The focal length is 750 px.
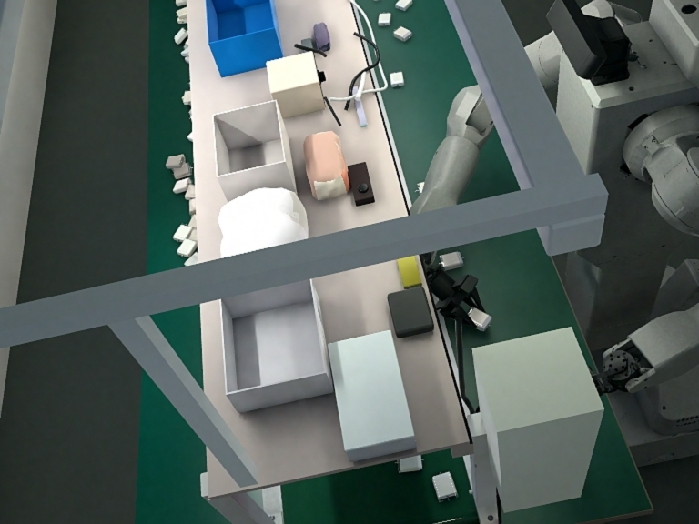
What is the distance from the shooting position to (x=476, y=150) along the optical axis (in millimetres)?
1797

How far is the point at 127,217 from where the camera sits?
3217 mm

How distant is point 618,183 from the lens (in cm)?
139.3

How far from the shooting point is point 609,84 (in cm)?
124.8

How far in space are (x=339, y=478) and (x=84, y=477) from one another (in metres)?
1.290

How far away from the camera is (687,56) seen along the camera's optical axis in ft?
3.964

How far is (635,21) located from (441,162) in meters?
0.517

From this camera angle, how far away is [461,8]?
3.325ft

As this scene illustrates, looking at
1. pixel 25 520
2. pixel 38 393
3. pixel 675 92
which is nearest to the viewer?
pixel 675 92

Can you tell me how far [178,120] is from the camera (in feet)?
7.908

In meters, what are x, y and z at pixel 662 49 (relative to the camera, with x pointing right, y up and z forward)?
(0.534, 0.363, 1.276)

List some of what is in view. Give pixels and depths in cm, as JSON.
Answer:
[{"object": "black box", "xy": [364, 187], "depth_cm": 151.0}, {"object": "dark grey case", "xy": [406, 312], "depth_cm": 132.9}, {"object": "peach packet", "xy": [324, 171], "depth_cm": 150.4}, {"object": "cream box", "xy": [298, 74], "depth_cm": 166.0}]

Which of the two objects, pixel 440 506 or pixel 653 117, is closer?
pixel 653 117

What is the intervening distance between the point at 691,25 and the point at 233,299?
893 mm

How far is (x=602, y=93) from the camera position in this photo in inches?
48.76

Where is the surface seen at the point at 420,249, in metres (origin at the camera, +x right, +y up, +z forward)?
(0.074, 0.013, 0.779)

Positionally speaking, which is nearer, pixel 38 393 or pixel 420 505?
pixel 420 505

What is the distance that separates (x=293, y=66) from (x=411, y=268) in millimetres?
584
